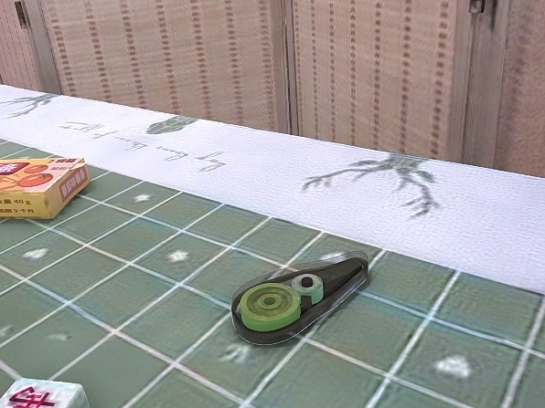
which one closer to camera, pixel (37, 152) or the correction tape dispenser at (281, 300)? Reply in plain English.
Comparing how far pixel (37, 152) and the correction tape dispenser at (281, 300) are from the camera, the nearer is the correction tape dispenser at (281, 300).
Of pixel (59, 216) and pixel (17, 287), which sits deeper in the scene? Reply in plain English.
Of pixel (59, 216) and pixel (17, 287), the more remote from the camera is pixel (59, 216).
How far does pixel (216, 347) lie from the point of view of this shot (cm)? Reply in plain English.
Pixel (216, 347) has a depth from the camera of 26.3 cm.
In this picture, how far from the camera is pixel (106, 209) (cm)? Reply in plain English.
The camera's distance to pixel (106, 209) comes out to 41.5 cm.
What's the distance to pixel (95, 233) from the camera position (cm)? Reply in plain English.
Pixel (95, 233) sits 38.1 cm from the camera.
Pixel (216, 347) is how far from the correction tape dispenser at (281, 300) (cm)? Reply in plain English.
The correction tape dispenser at (281, 300) and pixel (216, 347) sit about 4.1 cm from each other.
